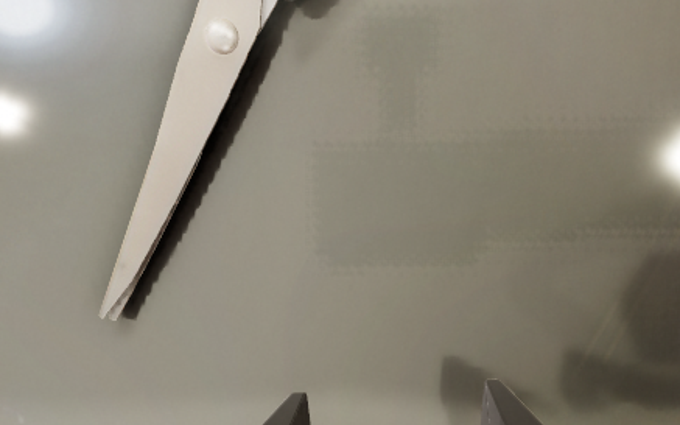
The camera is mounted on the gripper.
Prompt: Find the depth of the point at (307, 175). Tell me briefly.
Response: Around 6.7 inches.

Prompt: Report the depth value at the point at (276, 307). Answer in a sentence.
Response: The camera is 7.1 inches from the point at (276, 307).

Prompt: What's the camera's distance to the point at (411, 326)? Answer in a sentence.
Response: It's 7.0 inches away.

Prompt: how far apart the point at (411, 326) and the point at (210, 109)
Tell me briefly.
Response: Just about 3.4 inches.

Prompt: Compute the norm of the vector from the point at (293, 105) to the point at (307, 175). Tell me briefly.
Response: roughly 0.8 inches

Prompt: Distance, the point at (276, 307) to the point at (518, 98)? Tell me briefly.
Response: Approximately 3.8 inches.

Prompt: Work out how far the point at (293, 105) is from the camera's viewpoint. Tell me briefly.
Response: About 6.5 inches.

